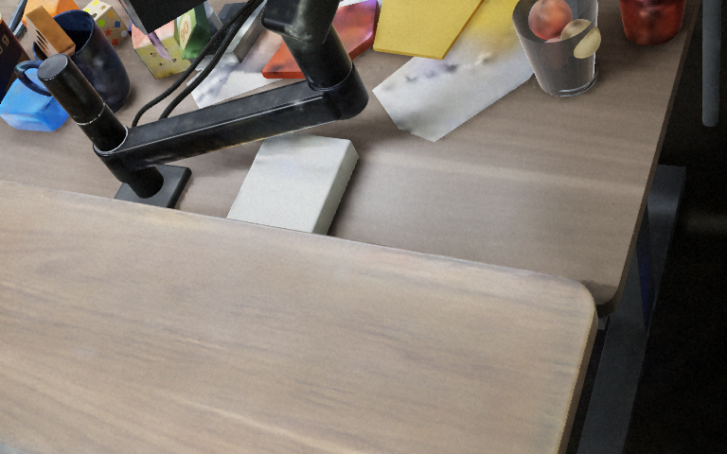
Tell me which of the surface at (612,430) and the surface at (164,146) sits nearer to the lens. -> the surface at (164,146)
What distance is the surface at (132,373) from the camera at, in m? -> 0.745 m
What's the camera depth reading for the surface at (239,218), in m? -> 0.891 m
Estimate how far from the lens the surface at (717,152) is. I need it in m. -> 1.694 m
